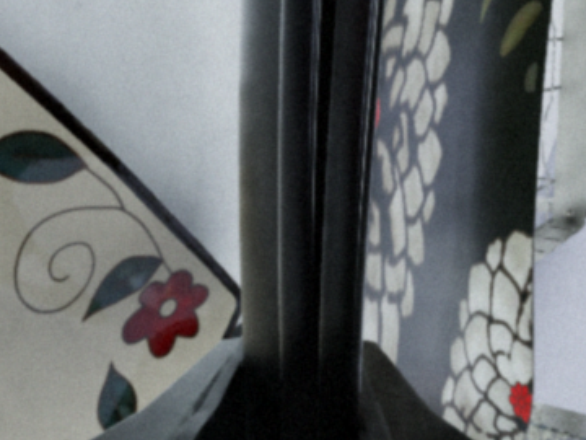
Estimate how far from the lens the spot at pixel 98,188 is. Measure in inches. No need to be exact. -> 12 inches
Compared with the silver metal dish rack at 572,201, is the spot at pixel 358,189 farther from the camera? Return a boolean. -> False
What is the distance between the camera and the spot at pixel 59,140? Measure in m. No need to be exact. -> 0.29 metres
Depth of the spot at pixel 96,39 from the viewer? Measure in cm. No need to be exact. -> 33 centimetres
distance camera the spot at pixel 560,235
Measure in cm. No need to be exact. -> 64 centimetres
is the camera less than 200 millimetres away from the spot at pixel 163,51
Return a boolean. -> False
